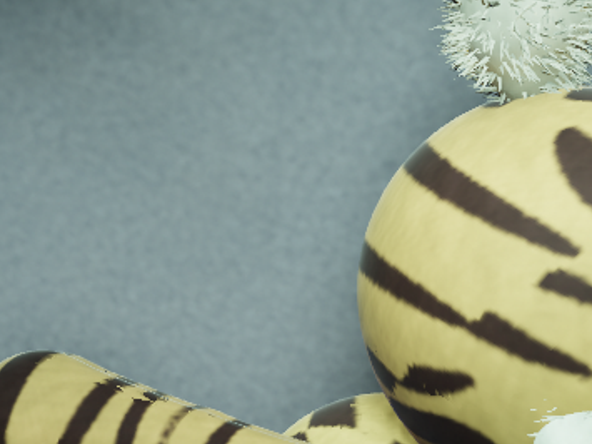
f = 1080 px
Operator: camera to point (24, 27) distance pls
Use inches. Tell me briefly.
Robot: From the viewpoint of this photo, point (24, 27) is 9.3 inches away.
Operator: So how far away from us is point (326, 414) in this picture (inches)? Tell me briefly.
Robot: From the lens, point (326, 414) is about 8.3 inches away.
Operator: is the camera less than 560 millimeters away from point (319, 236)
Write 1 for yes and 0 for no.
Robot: 1
